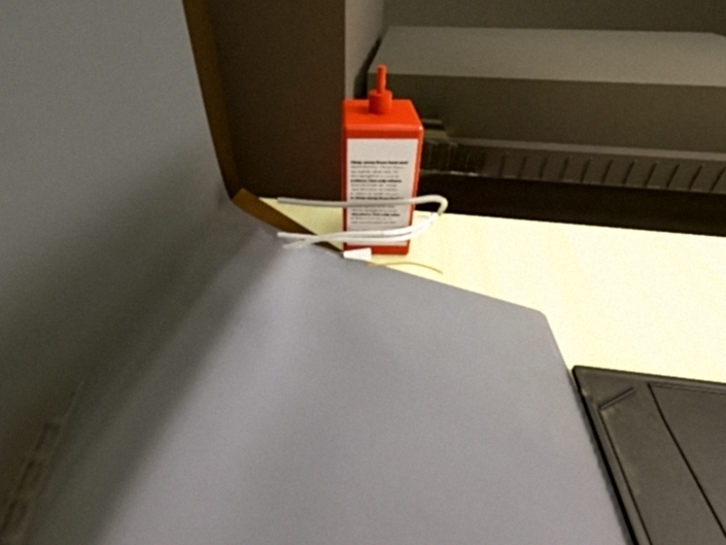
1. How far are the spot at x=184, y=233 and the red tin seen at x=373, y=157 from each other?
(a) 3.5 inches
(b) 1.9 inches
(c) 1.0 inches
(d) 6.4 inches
d
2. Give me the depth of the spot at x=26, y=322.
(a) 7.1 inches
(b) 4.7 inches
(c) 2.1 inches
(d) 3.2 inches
a
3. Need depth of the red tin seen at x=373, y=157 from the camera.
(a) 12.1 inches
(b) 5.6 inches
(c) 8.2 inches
a
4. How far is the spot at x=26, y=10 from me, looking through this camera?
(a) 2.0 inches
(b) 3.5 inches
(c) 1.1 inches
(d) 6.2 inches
d
